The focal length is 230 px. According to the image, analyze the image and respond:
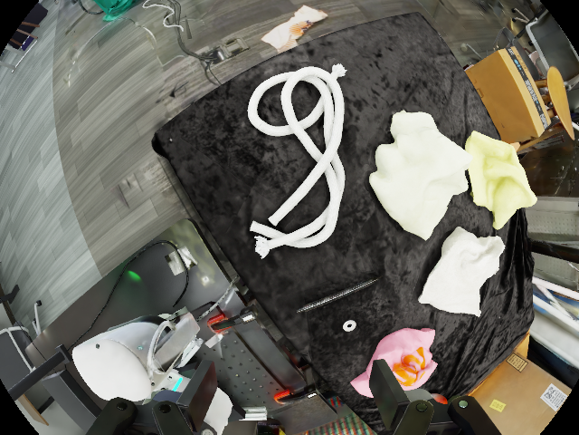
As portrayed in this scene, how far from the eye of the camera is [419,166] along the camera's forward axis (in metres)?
0.266

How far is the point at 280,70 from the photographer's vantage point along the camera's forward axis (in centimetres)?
30.5

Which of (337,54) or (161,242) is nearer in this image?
(337,54)

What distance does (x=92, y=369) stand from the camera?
156 millimetres

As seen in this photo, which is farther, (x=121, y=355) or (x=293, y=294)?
(x=293, y=294)

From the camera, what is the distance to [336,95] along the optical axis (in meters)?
0.287

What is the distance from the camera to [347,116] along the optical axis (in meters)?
0.315

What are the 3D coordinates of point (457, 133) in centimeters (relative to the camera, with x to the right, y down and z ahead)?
(31.0, -15.5, 32.2)

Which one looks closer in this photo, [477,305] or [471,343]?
[477,305]

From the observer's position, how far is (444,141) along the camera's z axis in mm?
242

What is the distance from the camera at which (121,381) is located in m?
0.158

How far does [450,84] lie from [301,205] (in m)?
0.381

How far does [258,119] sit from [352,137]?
140 mm

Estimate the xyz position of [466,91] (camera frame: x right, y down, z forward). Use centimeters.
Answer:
(36.1, -25.8, 31.6)

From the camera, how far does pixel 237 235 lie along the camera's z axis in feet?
1.058

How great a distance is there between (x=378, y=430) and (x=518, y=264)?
526 mm

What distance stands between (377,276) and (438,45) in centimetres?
48.1
